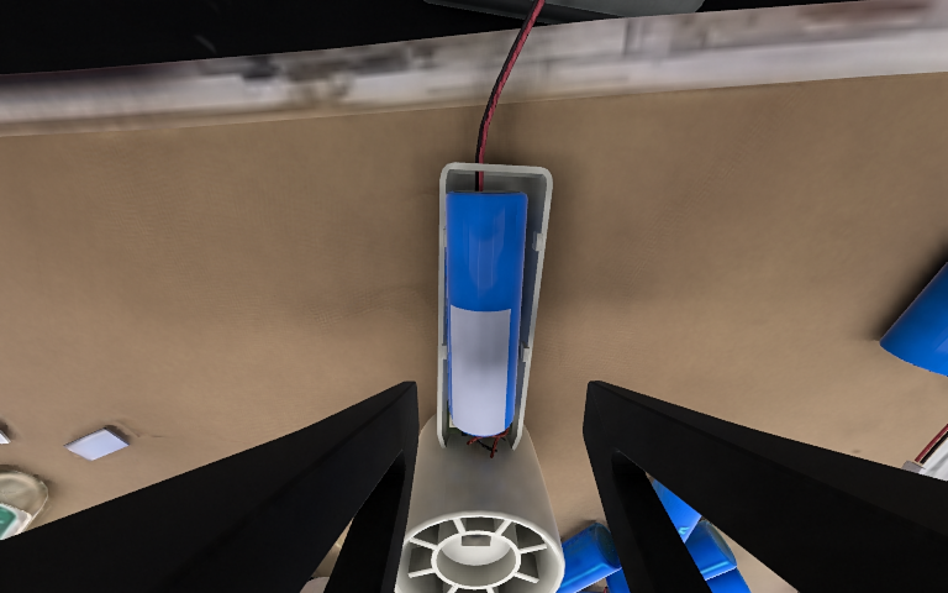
How should I move, left or right, to get my gripper in line with the surface at (352, 194)?
Left, as far as I can tell.
What distance is the blue battery at (473, 278) from the robot's fingertips?
32 millimetres away.
With a tolerance of 40 millimetres, is the gripper pointed at the surface at (359, 182)? (yes/no)
no
Ignoring left-right and up-down, how far ahead of the fingers along the gripper's axis is the surface at (352, 194)?
About 43 millimetres along the axis.
Before approaching the surface at (577, 512), how far must I move horizontally and vertically to be lined up?
52 millimetres to the right and 124 millimetres down, then it's aligned.
Give the along-axis distance from the fingertip plane to the surface at (577, 512).
77 millimetres from the fingertips.
In the wrist cam view, is the surface at (352, 194) up or down from where the gripper points, and by how much?
It's 46 millimetres up.
In gripper-forward terms, how far away is the surface at (359, 182) from the tips?
43 millimetres.
